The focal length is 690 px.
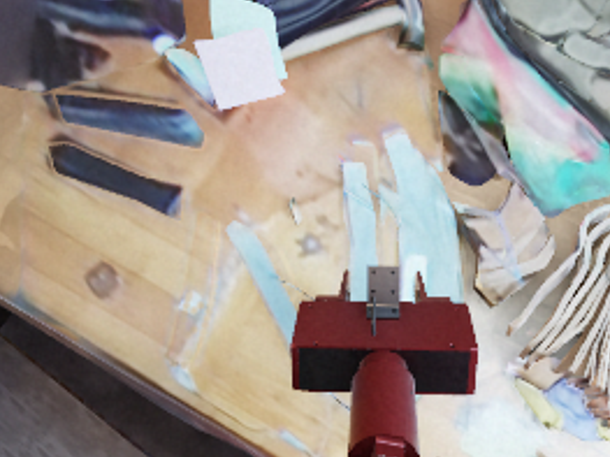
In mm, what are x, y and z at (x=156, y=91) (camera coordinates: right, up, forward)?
(-177, 161, 844)

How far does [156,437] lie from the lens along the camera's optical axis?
142.6 cm

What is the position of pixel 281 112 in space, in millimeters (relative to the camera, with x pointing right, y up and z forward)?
(-27, 132, 819)

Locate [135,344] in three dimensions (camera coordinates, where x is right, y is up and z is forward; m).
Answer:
(-0.182, -0.127, 0.739)

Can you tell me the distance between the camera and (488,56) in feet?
2.443

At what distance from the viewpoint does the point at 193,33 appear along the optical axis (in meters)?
0.868

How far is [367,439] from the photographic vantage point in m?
0.422

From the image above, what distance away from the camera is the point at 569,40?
0.703 m

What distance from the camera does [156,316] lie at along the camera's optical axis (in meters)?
0.747

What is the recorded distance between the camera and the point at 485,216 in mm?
714

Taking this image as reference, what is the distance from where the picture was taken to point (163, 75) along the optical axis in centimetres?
85.1

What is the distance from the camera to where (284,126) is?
0.812 metres
